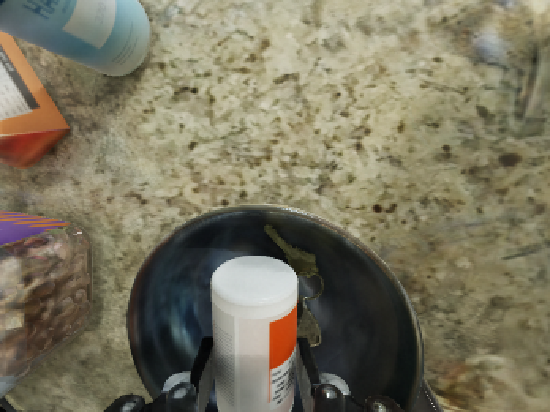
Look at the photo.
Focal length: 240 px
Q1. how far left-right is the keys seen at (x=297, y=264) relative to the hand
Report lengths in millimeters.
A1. right 34

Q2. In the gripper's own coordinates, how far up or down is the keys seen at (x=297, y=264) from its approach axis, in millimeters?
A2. up 39

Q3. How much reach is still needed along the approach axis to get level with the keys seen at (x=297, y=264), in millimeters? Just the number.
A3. 44

